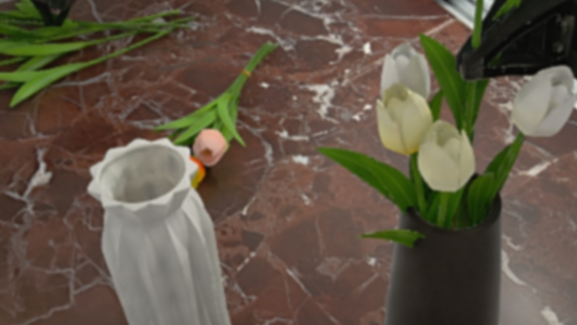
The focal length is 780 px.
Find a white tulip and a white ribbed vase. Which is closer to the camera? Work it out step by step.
White tulip: pixel (542, 95), depth ≈ 45.2 cm
White ribbed vase: pixel (181, 245), depth ≈ 54.7 cm
Comparison: 45.2 < 54.7
Closer: white tulip
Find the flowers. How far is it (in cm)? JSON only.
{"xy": [205, 126], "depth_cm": 86.8}
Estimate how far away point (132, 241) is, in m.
0.536
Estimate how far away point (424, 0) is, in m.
1.174
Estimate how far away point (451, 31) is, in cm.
110.6
